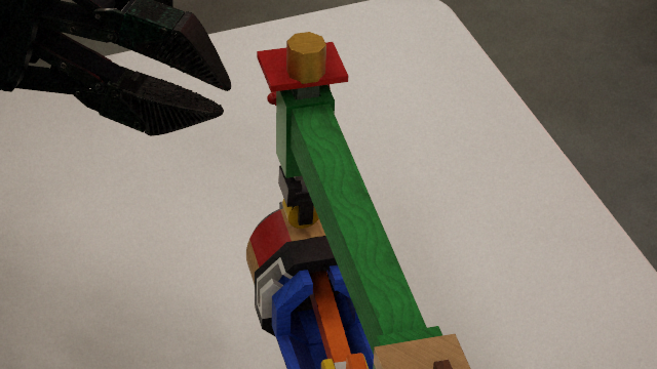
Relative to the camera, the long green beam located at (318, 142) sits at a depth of one hundred twenty-one centimetres.
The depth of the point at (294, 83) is one hundred twenty-three centimetres.
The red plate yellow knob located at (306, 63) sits one hundred twenty-two centimetres from the camera.
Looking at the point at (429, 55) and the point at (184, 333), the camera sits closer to the point at (184, 333).
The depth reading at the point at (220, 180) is one hundred fifty-seven centimetres.
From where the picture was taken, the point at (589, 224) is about one hundred fifty-four centimetres away.
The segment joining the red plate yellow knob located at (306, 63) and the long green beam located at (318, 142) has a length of five centimetres.
